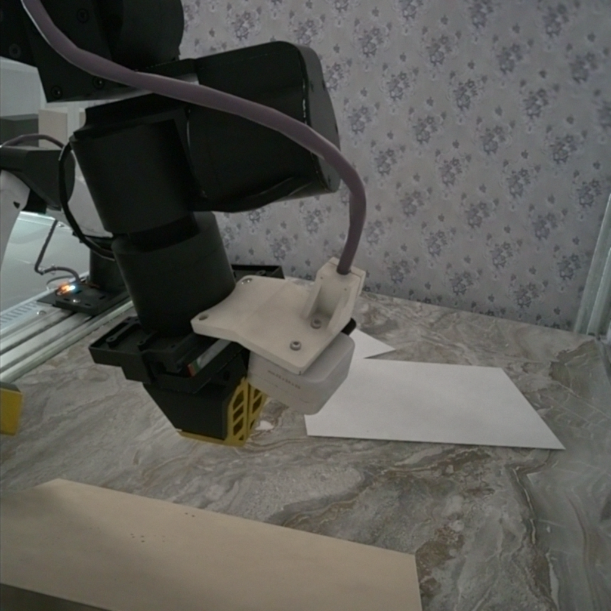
Input: Depth reading at the point at x=364, y=36 (cm)? Roughly is fine.
Output: 117 centimetres.
Input: Which has the larger distance to the camera, the point at x=398, y=118 or the point at x=162, y=195?
Output: The point at x=398, y=118.
Input: What distance separates the point at x=181, y=424 from the camera (cm)? Roughly is fine.
Output: 40 centimetres.
Input: I'm checking: the point at x=288, y=5 further than 260 centimetres from the camera?
Output: No.
